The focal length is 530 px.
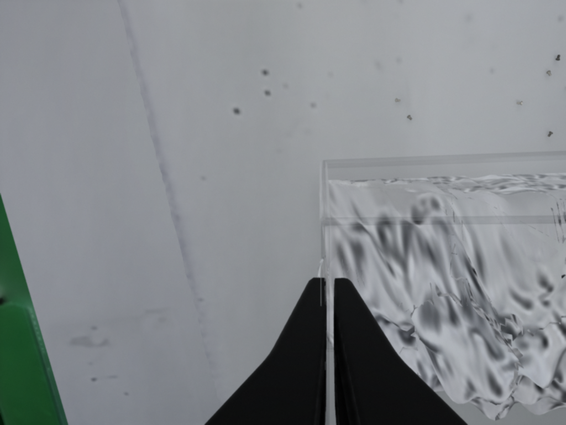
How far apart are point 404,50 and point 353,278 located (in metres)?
0.081

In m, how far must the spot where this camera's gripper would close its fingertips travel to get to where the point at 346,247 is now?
0.024

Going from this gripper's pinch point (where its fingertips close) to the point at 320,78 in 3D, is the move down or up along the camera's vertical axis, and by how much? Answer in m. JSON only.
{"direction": "up", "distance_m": 0.062}

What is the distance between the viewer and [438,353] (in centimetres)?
11.8

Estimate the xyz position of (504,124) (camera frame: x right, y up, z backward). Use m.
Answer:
(0.072, 0.028, -0.171)

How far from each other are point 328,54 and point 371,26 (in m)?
0.016

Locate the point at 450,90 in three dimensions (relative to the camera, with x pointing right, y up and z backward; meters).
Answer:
(0.054, 0.039, -0.170)

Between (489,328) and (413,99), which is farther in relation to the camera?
(413,99)

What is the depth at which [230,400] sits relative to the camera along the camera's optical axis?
6.5 cm

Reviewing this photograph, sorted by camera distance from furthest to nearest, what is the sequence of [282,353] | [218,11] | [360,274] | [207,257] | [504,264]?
[207,257] → [218,11] → [360,274] → [504,264] → [282,353]

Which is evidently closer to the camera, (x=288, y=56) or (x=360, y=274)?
(x=360, y=274)

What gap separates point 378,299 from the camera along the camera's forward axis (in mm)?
127

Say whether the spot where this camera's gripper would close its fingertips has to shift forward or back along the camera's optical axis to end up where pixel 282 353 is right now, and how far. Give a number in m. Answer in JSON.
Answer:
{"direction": "back", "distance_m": 0.036}

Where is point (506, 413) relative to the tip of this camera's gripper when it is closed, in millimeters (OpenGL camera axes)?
(40, -27, -6)

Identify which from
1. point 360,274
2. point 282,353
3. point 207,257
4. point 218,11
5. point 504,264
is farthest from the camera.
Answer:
point 207,257

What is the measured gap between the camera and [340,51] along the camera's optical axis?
169mm

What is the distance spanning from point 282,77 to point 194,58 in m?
0.030

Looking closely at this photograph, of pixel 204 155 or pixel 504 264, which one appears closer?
pixel 504 264

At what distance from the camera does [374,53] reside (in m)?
0.169

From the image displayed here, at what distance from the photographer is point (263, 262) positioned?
0.190m

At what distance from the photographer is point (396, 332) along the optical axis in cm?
12.9

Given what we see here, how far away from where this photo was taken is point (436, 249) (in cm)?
12.1

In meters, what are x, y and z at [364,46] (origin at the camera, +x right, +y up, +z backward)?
(0.026, 0.053, -0.168)

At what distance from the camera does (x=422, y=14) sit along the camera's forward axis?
16.4 centimetres

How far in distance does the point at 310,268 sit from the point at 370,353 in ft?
0.370
